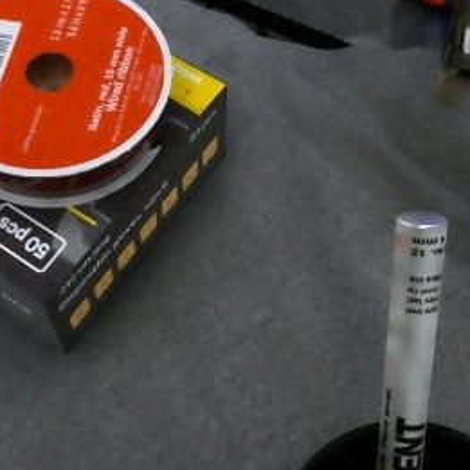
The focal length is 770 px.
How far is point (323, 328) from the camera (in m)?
0.35
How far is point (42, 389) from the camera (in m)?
0.34
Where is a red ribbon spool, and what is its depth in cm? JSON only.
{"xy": [40, 49], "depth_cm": 32.0}
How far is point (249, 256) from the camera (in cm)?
37.0
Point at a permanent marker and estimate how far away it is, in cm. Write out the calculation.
Position in the image: (420, 251)
Endpoints: (382, 398), (428, 402)
Apparent size = sqrt((428 - 382)^2 + (402 - 398)^2) = 46 px
Actual size ≈ 1.2 cm
Distance = focal length * actual size / apparent size = 770 * 1.2 / 46 = 20.1 cm
